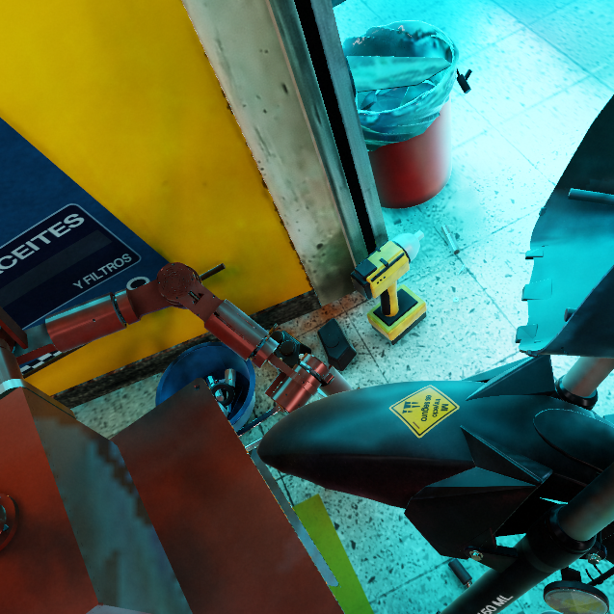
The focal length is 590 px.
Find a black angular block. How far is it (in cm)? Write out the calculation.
Position in the image: (332, 344)
Endpoints: (322, 326), (346, 366)
Size in pixels = sqrt((346 - 322)^2 + (366 - 326)^2) = 47 px
Real size: about 11.3 cm
Depth = focal length * real size / size in pixels = 590 * 11.3 / 47 = 141.9 cm
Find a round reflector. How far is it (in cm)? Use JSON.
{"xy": [575, 592], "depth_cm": 53.4}
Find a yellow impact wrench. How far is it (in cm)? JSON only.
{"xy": [400, 306], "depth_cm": 132.8}
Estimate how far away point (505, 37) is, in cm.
177.5
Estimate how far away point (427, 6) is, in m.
1.949
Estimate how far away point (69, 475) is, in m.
0.699
